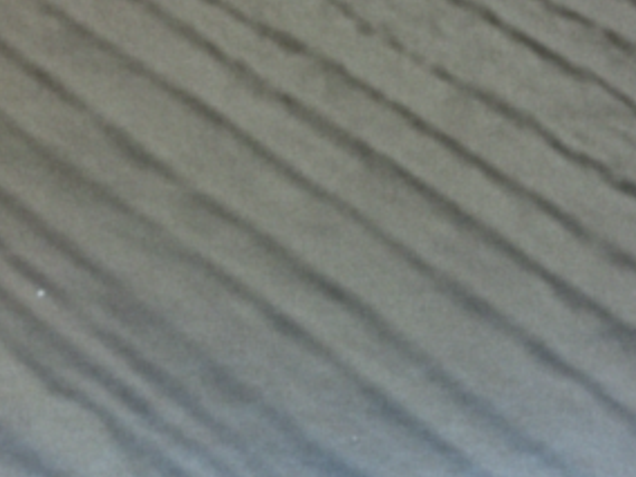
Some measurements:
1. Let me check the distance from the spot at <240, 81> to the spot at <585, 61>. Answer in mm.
~49 mm
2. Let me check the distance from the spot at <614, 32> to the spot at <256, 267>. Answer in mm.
~64 mm
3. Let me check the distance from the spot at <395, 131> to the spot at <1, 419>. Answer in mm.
~63 mm
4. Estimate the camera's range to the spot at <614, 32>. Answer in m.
It's roughly 0.191 m from the lens.
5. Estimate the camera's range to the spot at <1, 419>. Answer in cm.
I'd estimate 15.7 cm.
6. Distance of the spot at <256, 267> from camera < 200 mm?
yep
